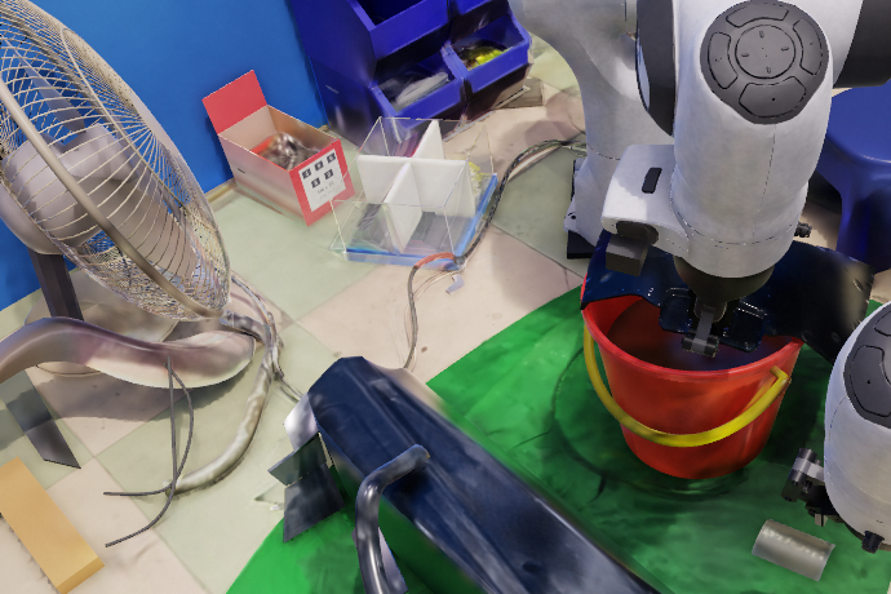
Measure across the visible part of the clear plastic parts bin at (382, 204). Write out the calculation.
Physical span: about 22.0 cm
Opposite edges: (335, 188), (491, 195)
Span in pixels = sqrt((491 - 335)^2 + (195 - 188)^2) = 156 px
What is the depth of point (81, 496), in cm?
114.0
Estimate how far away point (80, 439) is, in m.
1.200
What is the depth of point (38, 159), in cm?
107.9
